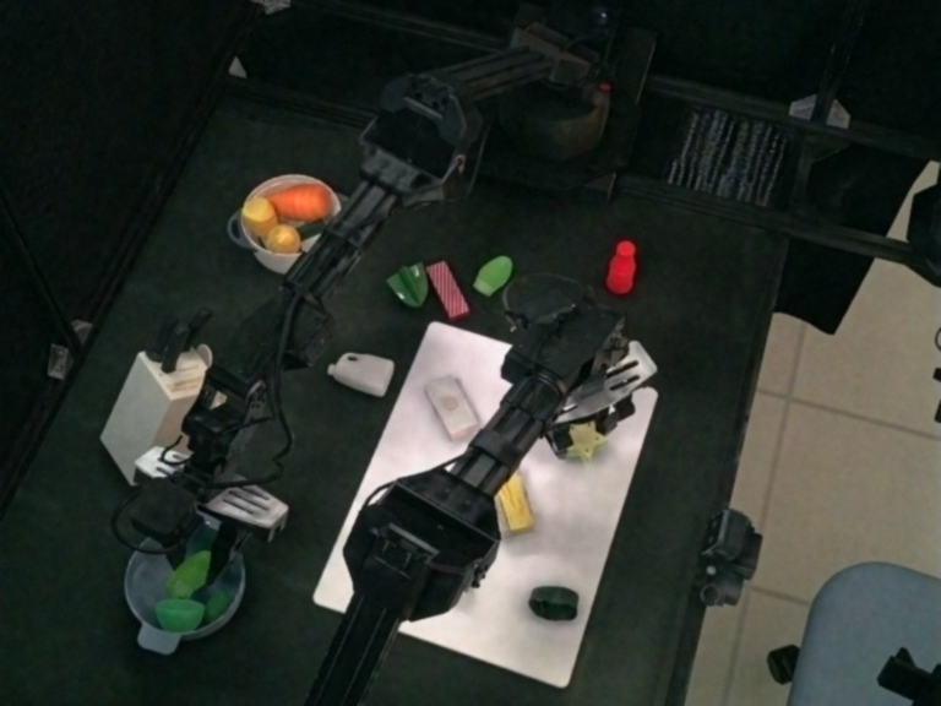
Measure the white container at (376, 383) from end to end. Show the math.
Actual span ≈ 6.3 cm
Endpoints: (335, 364), (389, 379)
Apparent span = √((389 - 335)² + (379 - 364)²) = 56 px
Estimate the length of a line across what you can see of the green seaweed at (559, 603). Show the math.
Actual span ≈ 5.1 cm
Endpoints: (529, 599), (576, 606)
Apparent span = √((576 - 529)² + (606 - 599)²) = 48 px
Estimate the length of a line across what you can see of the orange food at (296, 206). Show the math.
Actual span ≈ 4.2 cm
Endpoints: (296, 185), (296, 221)
Apparent span = 221 - 185 = 36 px
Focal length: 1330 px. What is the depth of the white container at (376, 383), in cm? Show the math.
Distance from the camera = focal length · actual span / apparent span = 1330 · 6.3 / 56 = 149.6 cm
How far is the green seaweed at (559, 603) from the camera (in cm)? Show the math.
Distance from the camera = focal length · actual span / apparent span = 1330 · 5.1 / 48 = 141.3 cm
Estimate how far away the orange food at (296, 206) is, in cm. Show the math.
Distance from the camera = focal length · actual span / apparent span = 1330 · 4.2 / 36 = 155.2 cm
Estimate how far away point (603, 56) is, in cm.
165.5
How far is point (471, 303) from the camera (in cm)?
156.2
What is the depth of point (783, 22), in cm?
162.2
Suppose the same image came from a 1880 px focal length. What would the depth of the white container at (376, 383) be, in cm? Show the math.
Distance from the camera = focal length · actual span / apparent span = 1880 · 6.3 / 56 = 211.5 cm
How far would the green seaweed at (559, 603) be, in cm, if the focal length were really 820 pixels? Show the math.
Distance from the camera = focal length · actual span / apparent span = 820 · 5.1 / 48 = 87.1 cm
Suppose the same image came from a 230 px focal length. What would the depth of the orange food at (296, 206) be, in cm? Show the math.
Distance from the camera = focal length · actual span / apparent span = 230 · 4.2 / 36 = 26.8 cm
